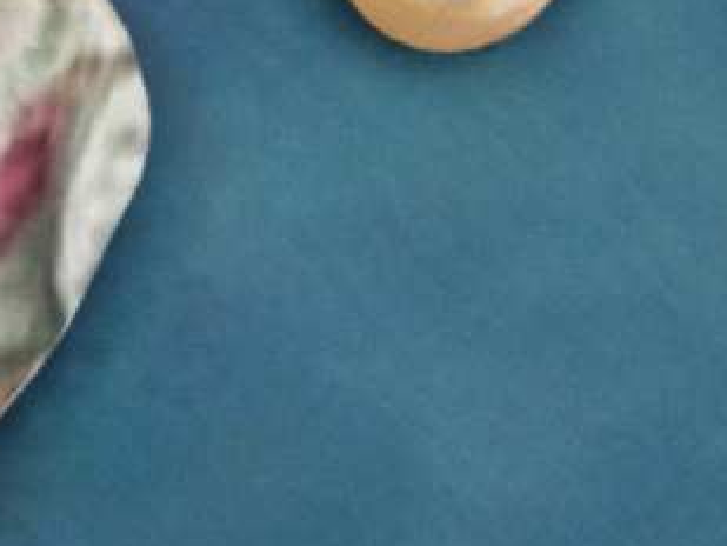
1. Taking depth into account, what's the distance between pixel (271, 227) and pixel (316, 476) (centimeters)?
2.8 cm
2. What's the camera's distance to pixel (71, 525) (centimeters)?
52.8 cm
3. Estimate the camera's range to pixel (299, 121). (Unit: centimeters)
54.8 cm
